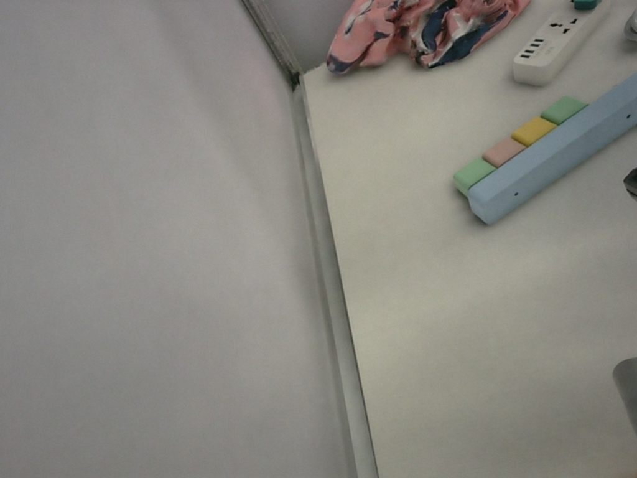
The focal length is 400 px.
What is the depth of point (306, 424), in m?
0.374
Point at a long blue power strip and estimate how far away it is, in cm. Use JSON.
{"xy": [513, 178], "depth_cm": 43.0}
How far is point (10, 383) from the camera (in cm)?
15.7
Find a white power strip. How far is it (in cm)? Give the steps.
Position in the image: (556, 40)
Edge pixels: (543, 24), (575, 51)
Size in the image = sqrt((575 - 543)^2 + (51 - 24)^2) = 42 px
Physical size ≈ 5.7 cm
Distance = focal length * physical size / size in the image = 400 * 5.7 / 42 = 54.3 cm
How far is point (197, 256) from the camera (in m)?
0.310
